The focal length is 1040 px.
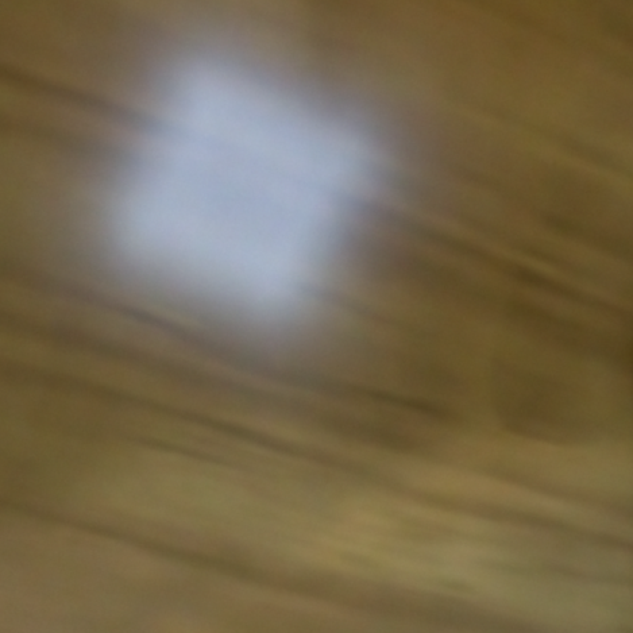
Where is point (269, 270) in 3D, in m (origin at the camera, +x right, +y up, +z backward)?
(-0.006, 0.006, -0.134)

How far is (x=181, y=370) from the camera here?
0.140 meters

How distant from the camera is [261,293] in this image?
135 millimetres

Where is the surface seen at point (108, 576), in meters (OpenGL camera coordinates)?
(-0.028, -0.035, -0.153)

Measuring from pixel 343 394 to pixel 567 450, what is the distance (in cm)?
3.3

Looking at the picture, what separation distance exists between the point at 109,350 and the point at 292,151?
3.5cm

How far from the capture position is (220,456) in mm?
145

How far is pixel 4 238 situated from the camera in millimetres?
131

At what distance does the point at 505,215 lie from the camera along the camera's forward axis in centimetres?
13.1

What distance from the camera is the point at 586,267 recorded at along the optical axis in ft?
0.442

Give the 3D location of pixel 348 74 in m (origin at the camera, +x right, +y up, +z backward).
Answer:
(0.004, 0.029, -0.123)

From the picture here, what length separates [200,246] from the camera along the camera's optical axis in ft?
0.434

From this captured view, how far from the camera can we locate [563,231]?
0.132 meters

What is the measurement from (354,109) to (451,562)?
2.69 inches

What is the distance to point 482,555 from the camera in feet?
0.504
